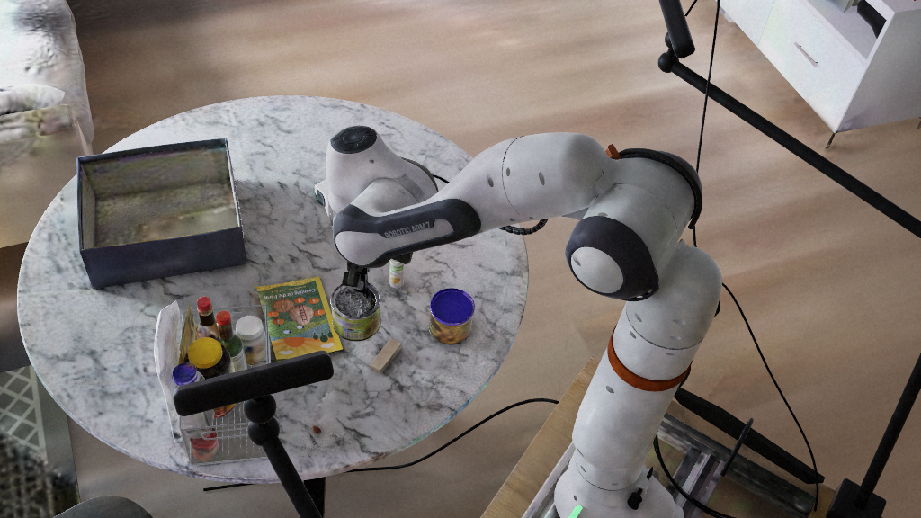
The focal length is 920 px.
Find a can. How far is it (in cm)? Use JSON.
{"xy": [461, 334], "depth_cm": 180.3}
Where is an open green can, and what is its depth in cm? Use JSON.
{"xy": [357, 309], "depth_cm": 159.9}
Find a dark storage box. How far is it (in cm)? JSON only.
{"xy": [120, 203], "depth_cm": 199.3}
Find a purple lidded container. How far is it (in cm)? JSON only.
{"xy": [455, 309], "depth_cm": 179.1}
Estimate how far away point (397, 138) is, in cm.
220.4
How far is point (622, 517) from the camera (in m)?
1.486
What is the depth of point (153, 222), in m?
1.965
